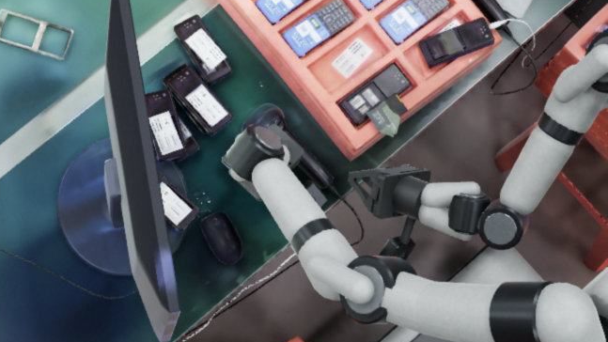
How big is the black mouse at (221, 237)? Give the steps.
Physical size ≈ 8.4 cm
Edge pixels: (210, 214), (234, 262)
Size in pixels = √((234 - 210)² + (262 - 214)²) = 54 px
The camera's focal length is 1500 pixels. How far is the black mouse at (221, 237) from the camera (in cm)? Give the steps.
Distance from the camera = focal length × physical size / size in pixels = 1500 × 8.4 / 54 = 233.3 cm
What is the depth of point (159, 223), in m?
2.003
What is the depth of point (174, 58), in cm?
242.0
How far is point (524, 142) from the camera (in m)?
3.050
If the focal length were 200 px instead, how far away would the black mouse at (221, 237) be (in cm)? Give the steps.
Distance from the camera = focal length × physical size / size in pixels = 200 × 8.4 / 54 = 31.1 cm
